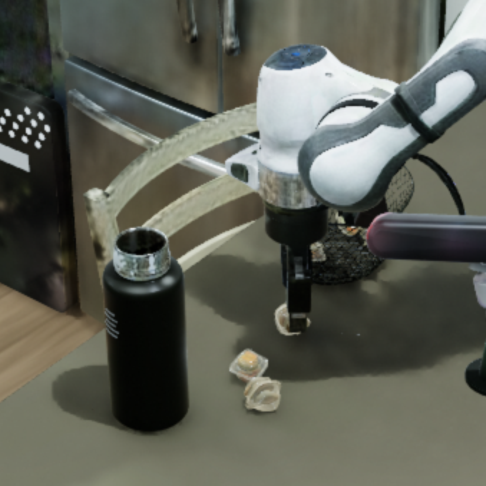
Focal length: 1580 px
In this photo, of the wooden chair at pixel (105, 218) and the black water bottle at pixel (155, 306), the one closer to the camera is the black water bottle.
The width across the black water bottle at pixel (155, 306) works out to 0.3 feet.
The length of the black water bottle at pixel (155, 306) is about 0.8 feet.
Measured from the camera, the farther of the small plastic container at pixel (255, 393) and the black flat panel at pixel (16, 251) is the black flat panel.
